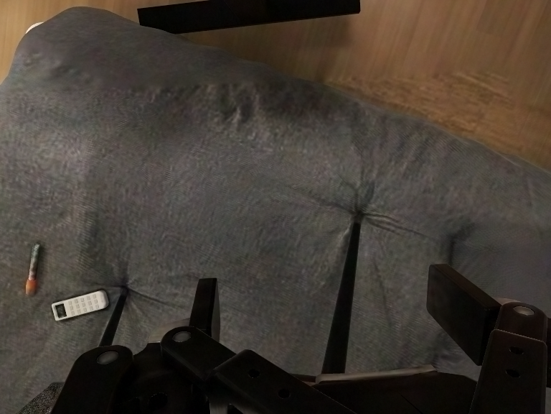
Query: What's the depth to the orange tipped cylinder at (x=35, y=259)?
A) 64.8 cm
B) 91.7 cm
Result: B
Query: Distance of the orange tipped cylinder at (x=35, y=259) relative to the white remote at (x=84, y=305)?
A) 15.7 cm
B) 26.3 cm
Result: A
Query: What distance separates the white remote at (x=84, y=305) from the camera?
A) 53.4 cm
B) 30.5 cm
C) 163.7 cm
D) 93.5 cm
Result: D
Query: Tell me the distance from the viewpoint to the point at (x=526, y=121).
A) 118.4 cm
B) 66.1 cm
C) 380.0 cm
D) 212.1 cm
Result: A
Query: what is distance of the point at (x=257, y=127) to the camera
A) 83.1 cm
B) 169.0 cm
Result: A
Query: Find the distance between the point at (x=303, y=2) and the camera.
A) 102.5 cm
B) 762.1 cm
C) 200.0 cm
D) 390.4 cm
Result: A
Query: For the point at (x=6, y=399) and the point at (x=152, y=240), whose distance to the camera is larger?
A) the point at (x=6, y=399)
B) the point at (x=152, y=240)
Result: A
